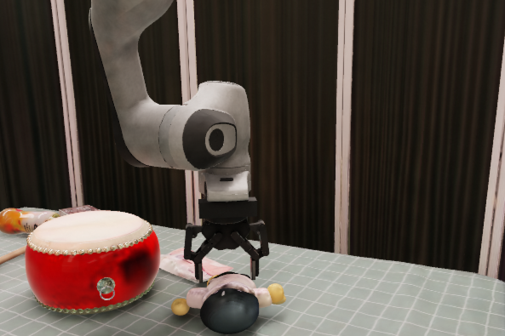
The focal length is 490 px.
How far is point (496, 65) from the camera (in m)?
0.941
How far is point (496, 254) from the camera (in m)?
0.985
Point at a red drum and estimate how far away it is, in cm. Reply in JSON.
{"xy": [63, 272], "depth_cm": 79.4}
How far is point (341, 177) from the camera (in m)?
1.400
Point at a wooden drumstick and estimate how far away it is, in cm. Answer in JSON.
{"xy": [12, 254], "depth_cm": 110.4}
